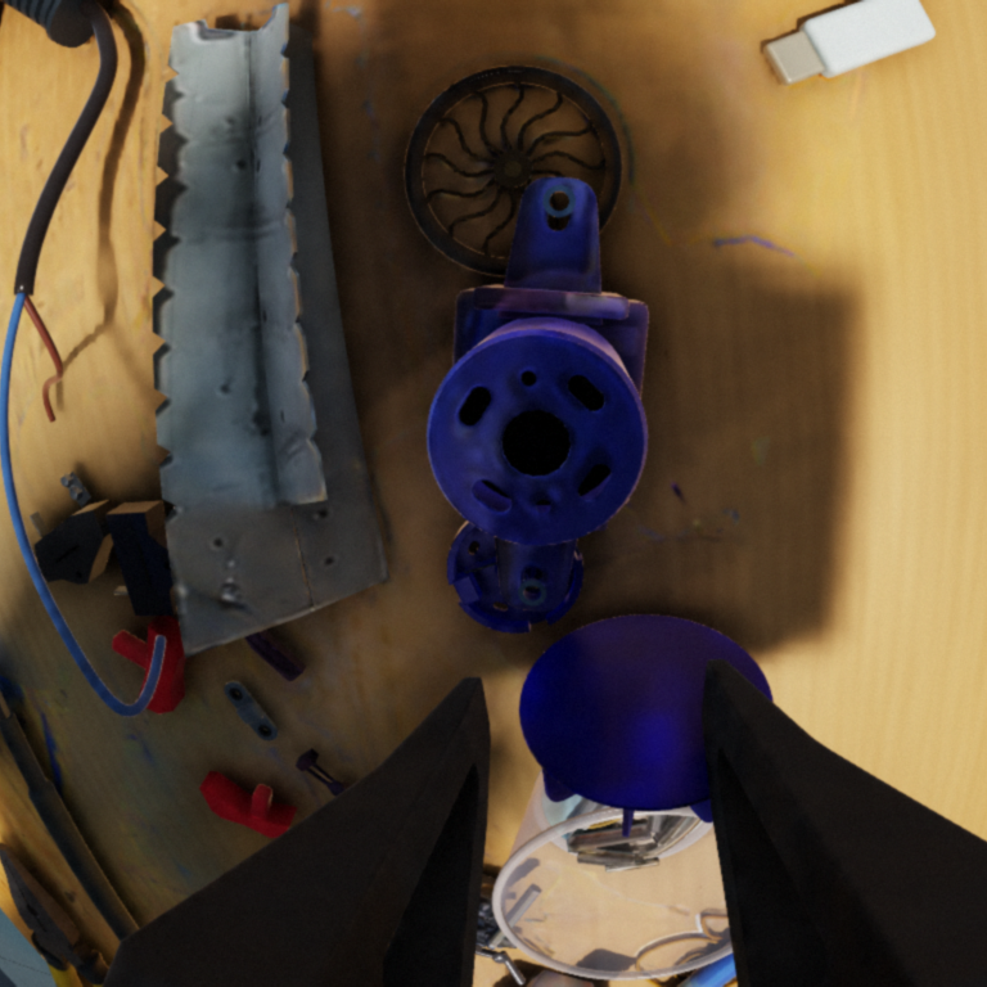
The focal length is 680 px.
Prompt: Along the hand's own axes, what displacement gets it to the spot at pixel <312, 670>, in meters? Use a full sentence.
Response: The fingertips will meet the spot at pixel <312, 670> after a gripper-frame move of 0.065 m left, 0.023 m down and 0.031 m forward.

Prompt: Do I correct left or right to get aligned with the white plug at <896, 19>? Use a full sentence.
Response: With respect to the fingers, the white plug at <896, 19> is located on the right.

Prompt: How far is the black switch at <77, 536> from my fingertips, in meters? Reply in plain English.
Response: Distance from the fingertips to the black switch at <77, 536>: 0.122 m.

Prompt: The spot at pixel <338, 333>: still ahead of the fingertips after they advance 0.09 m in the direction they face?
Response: No.

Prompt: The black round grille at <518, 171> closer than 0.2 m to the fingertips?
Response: Yes.

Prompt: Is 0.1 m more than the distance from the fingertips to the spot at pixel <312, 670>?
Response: Yes.

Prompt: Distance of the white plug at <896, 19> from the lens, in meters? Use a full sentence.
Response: In this image, the depth of the white plug at <896, 19> is roughly 0.099 m.

